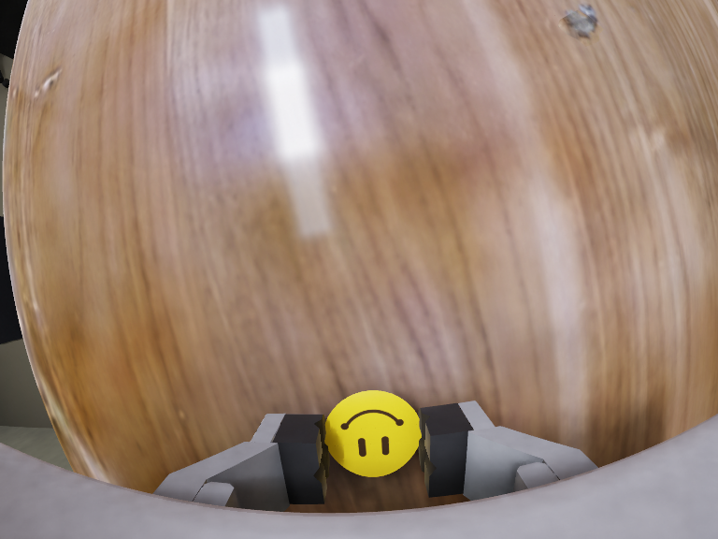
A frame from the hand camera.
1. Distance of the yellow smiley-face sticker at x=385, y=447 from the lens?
3 inches
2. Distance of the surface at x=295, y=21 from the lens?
4 inches
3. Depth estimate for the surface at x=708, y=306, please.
4 inches
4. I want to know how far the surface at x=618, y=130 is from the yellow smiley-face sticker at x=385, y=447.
5 inches
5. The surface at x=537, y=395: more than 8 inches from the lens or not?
no
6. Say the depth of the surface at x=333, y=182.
4 inches
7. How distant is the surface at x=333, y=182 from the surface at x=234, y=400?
3 inches
